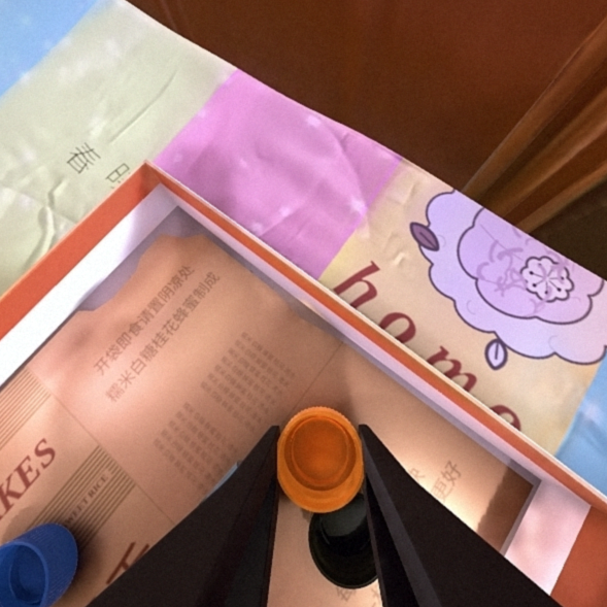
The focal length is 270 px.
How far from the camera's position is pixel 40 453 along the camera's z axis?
129 mm

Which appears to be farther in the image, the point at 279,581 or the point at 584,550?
the point at 279,581

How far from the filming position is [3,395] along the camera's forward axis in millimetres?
136

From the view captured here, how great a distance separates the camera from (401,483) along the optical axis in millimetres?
64

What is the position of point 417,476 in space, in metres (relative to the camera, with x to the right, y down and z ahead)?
(0.050, 0.075, 0.120)

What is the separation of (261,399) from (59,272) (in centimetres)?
10.9

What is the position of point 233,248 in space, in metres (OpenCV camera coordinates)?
(-0.038, -0.030, 0.147)

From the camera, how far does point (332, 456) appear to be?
0.339 ft

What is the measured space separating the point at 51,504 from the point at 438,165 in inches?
21.79

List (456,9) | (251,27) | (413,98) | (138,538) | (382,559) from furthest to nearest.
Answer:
(251,27), (413,98), (456,9), (138,538), (382,559)

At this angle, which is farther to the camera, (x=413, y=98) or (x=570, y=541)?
(x=413, y=98)

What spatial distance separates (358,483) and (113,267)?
0.156m

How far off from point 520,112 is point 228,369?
0.423m

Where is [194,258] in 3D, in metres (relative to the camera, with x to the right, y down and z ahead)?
(-0.059, -0.025, 0.146)

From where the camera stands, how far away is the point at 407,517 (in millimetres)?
53

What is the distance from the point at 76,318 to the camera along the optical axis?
142mm

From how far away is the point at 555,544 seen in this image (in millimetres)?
101

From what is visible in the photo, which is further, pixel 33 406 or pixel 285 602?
pixel 33 406

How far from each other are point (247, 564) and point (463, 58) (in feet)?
1.499

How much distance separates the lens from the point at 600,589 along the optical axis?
8.5cm

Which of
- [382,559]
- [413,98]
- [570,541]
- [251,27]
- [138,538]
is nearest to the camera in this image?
[382,559]

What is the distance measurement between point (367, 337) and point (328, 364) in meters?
0.027

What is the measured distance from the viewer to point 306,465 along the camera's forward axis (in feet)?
0.339
